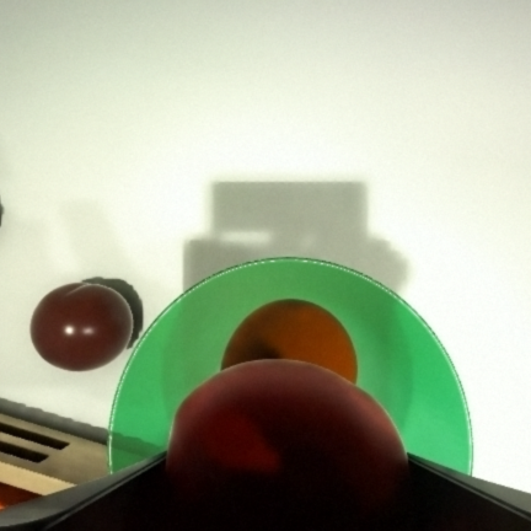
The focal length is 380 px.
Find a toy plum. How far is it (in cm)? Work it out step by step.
Pixel: (69, 314)
Opposite edges: (81, 282), (81, 370)
Span in the image = 370 - 282 = 88 px
Actual span: about 4.9 cm
Distance = focal length * actual span / span in the image = 380 * 4.9 / 88 = 21.2 cm
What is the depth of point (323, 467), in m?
0.09
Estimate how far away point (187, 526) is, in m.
0.09
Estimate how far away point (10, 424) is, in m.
0.23
